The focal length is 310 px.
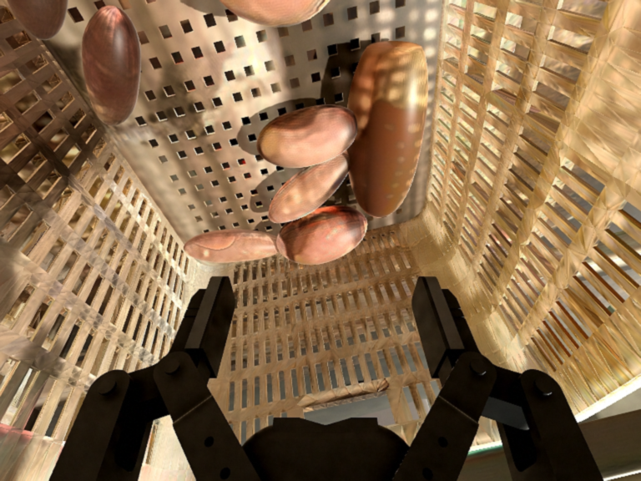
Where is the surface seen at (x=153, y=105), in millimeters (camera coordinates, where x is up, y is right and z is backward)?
(126, -156, -289)

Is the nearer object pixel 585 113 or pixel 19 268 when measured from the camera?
pixel 585 113

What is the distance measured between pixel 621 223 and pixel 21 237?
0.339m

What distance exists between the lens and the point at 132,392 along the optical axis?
9.9 centimetres

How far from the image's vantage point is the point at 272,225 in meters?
0.410

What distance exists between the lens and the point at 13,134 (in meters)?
0.200

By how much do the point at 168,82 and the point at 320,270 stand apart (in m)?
0.264

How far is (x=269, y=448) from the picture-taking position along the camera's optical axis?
3.36 inches

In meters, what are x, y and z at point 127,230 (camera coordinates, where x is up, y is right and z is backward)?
(0.009, -0.185, -0.295)

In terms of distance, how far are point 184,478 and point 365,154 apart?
340mm

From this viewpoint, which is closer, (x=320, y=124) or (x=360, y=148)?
(x=320, y=124)

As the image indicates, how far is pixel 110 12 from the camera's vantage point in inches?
8.10

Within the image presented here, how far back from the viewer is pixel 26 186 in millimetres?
201

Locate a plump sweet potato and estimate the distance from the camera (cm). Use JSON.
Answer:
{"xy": [332, 232], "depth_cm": 36.3}

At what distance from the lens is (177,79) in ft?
0.904

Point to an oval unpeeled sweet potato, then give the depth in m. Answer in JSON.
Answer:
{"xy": [311, 130], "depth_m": 0.280}

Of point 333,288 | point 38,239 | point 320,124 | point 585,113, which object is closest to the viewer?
point 585,113

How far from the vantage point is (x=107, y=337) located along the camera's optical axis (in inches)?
9.54
